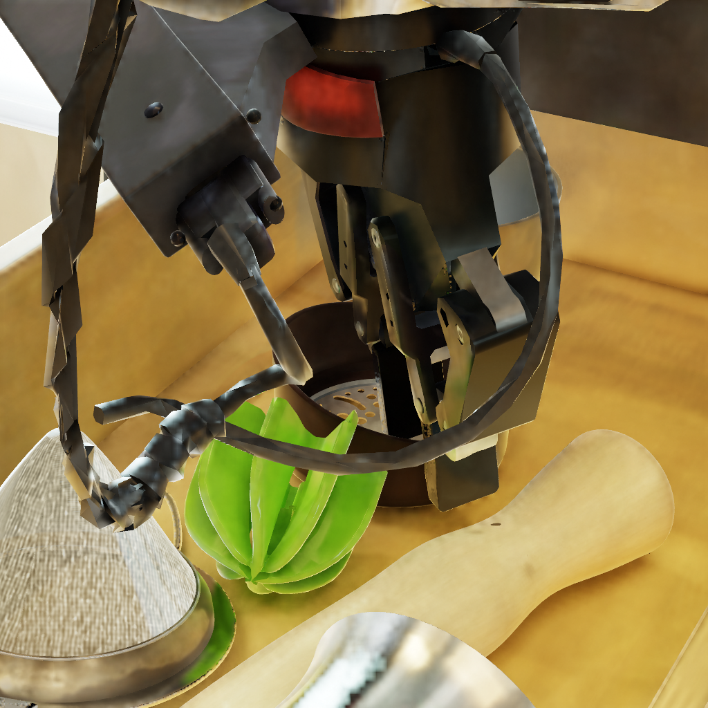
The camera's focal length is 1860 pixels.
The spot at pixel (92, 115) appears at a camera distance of 28 cm.
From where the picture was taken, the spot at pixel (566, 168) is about 77 cm away.
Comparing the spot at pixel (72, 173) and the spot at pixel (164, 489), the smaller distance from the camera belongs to the spot at pixel (72, 173).
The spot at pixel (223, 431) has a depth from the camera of 42 cm.
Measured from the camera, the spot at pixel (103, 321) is 63 cm away.
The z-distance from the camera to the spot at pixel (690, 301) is 75 cm.
